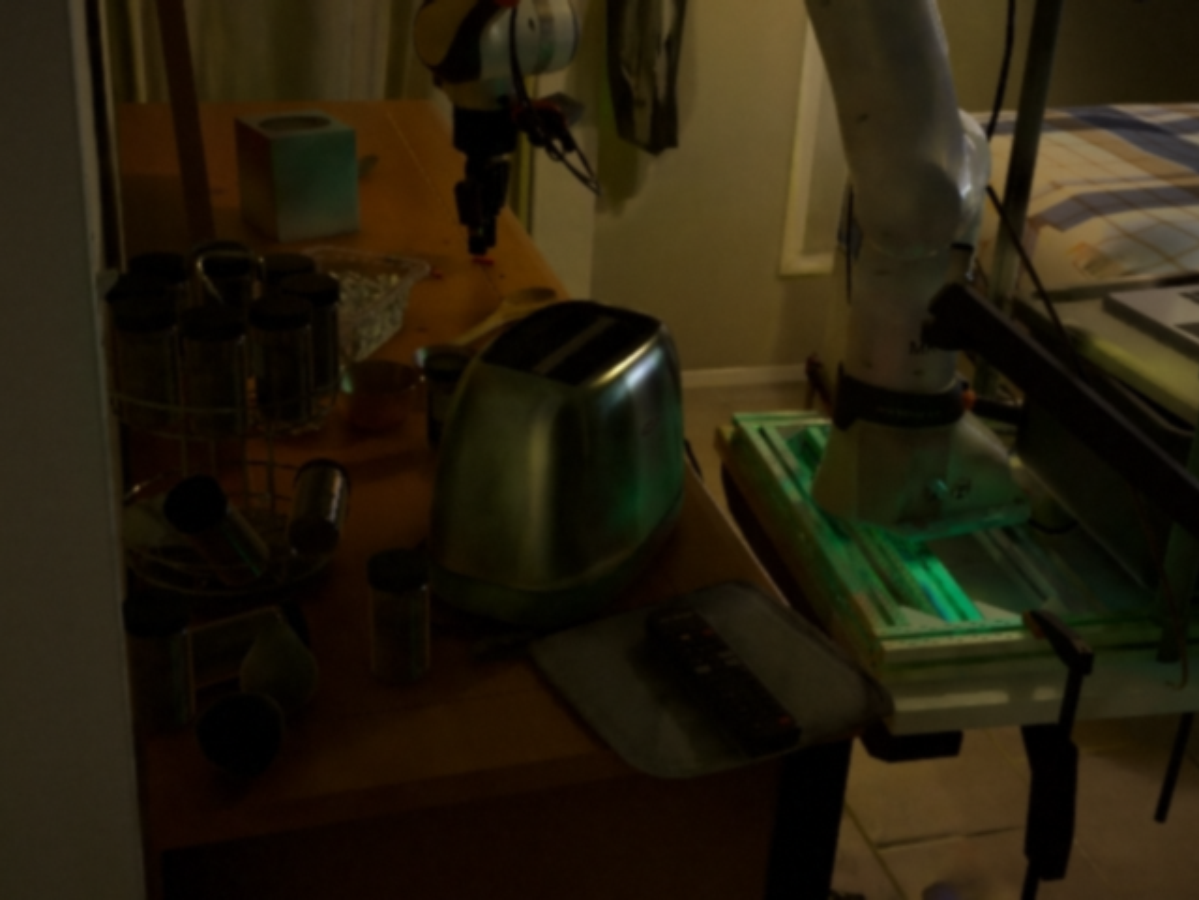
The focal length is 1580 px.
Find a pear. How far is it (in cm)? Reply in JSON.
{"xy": [265, 666], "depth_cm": 105.4}
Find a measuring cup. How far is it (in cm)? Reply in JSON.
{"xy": [381, 392], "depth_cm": 154.1}
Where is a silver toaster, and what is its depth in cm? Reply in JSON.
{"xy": [527, 424], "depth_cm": 114.7}
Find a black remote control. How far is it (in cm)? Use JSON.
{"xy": [727, 689], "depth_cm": 109.9}
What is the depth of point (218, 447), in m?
1.44
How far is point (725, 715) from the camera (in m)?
1.07
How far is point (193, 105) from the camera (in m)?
1.25
